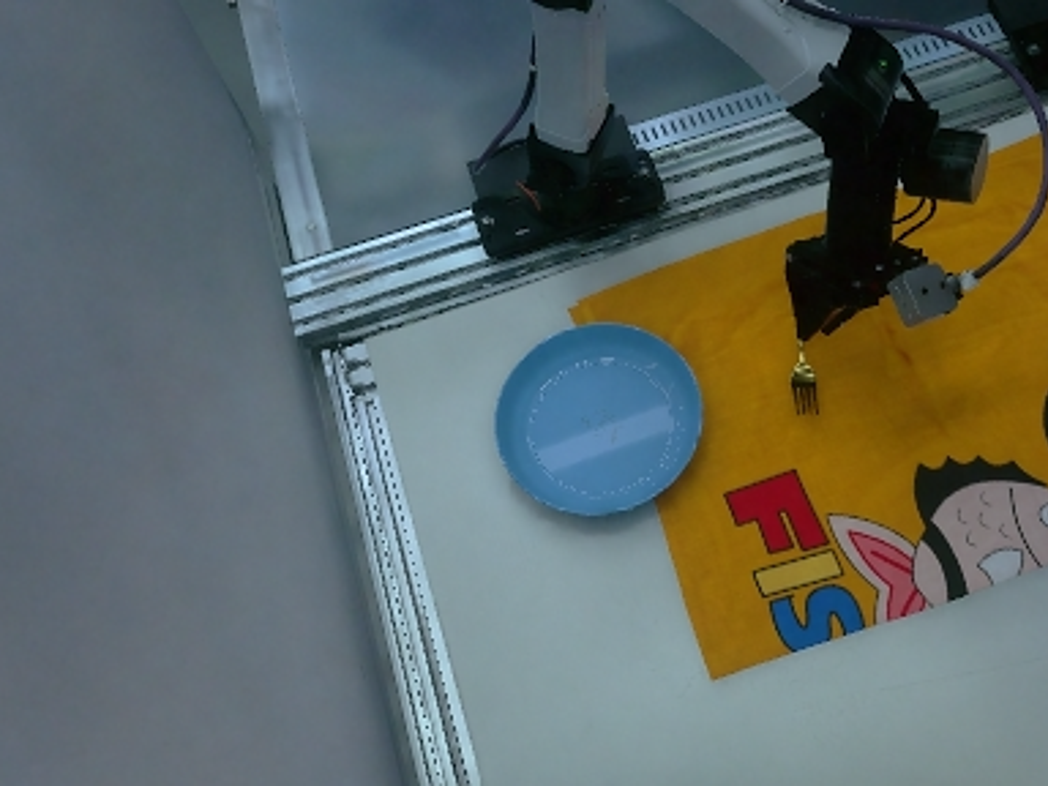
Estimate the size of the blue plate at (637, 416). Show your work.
Real size ≈ 19.7 cm
Edges: (526, 491), (670, 346)
Size in the image = √((670 − 526)² + (491 − 346)²) = 204 px
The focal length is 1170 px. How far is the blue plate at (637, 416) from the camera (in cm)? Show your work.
Distance from the camera = focal length × real size / size in the image = 1170 × 19.7 / 204 = 113.0 cm
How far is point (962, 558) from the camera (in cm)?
104.2
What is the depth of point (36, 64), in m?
0.70
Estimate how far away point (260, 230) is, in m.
1.23
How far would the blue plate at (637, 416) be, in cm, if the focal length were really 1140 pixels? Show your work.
Distance from the camera = focal length × real size / size in the image = 1140 × 19.7 / 204 = 110.1 cm
